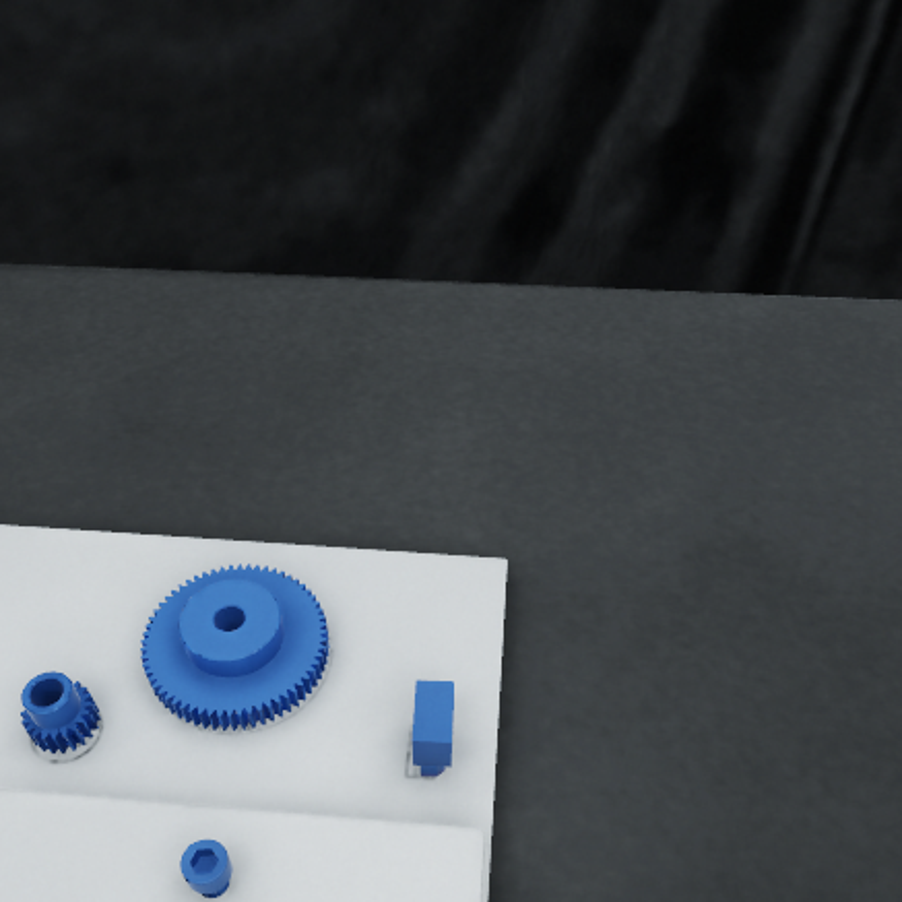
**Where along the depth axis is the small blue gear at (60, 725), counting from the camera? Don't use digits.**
three hundred ten millimetres

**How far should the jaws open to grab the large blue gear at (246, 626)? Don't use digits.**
sixty-one millimetres

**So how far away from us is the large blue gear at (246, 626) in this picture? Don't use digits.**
three hundred twenty-three millimetres

